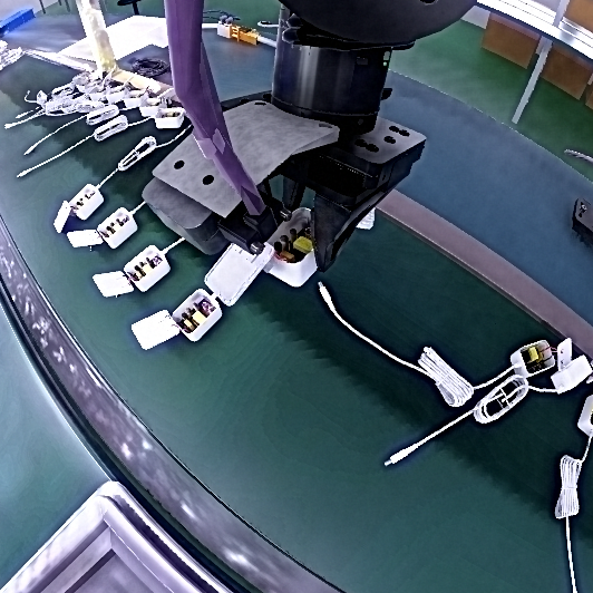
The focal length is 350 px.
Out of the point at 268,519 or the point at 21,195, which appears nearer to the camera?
the point at 268,519

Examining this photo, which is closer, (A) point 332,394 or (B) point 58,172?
(A) point 332,394

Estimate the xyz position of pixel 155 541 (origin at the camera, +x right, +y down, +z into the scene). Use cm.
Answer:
(-12.5, 21.7, 24.1)

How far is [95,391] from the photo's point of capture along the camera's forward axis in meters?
0.34

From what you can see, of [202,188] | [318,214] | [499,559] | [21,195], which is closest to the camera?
[202,188]

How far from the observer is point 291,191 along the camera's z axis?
232 mm

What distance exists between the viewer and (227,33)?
75.3 centimetres

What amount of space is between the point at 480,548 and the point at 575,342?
28.1 centimetres

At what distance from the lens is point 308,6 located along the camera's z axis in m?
0.06

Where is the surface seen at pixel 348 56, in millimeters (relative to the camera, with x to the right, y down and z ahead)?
(22, -102, 123)

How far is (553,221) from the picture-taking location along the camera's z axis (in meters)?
0.46

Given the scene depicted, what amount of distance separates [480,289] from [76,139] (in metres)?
0.77

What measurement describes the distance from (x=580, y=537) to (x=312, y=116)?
50.4cm

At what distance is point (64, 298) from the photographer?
398 millimetres

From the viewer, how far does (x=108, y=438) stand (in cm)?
31.4

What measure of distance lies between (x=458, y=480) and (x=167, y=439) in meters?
0.30

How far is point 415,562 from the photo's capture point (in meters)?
0.26

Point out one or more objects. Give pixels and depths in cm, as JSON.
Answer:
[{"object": "large white sheet", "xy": [133, 26], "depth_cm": 92.2}, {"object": "white adapter", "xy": [173, 116], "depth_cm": 55.0}]
